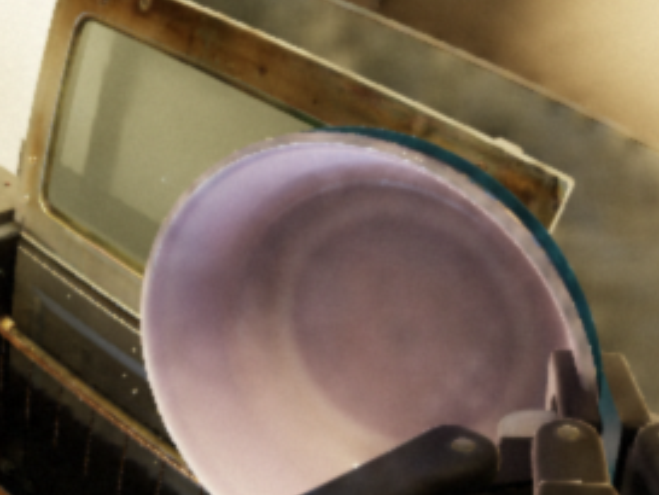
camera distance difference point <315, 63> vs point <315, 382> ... 161 mm
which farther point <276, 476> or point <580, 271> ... Point <580, 271>
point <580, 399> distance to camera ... 135 mm
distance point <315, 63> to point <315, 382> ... 208 mm
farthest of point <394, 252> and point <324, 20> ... Point <324, 20>
